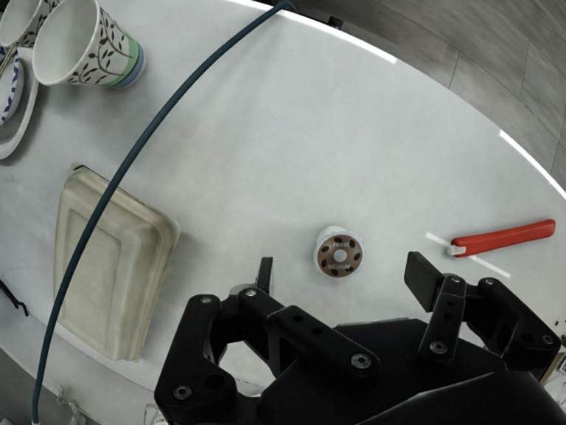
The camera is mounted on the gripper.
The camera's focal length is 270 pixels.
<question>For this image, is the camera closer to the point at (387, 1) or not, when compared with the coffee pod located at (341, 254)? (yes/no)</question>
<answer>No.</answer>
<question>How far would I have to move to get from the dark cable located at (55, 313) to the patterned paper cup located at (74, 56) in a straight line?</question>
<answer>26.0 cm.</answer>
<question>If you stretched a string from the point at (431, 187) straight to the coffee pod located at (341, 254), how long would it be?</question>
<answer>13.6 cm.</answer>
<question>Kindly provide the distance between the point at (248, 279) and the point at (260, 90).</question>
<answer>20.9 cm.</answer>
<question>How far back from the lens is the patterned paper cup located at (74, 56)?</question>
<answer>19.8 cm.</answer>
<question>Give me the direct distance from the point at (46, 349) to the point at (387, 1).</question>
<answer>152.3 cm.</answer>
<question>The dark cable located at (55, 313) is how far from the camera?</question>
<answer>16.8 cm.</answer>
